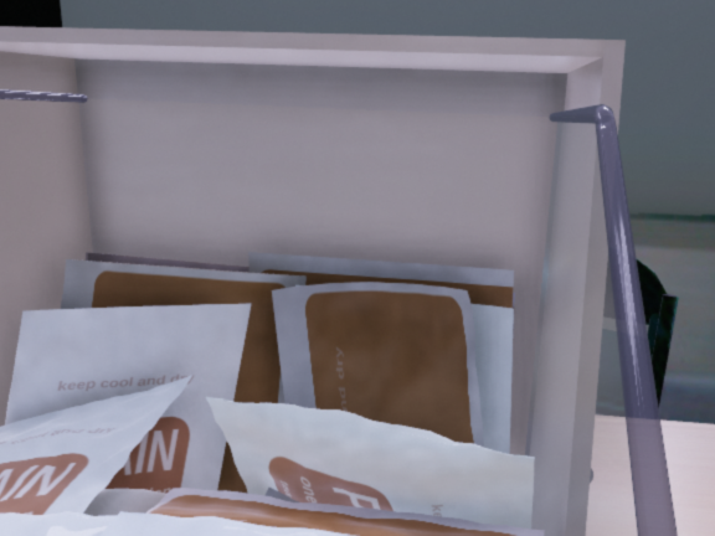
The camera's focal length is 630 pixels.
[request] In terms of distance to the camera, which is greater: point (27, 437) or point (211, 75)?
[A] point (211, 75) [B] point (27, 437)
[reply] [A] point (211, 75)
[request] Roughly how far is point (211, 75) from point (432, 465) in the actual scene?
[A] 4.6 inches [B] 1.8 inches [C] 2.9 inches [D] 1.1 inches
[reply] [A] 4.6 inches
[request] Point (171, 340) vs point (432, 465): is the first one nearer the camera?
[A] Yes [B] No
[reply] [B] No
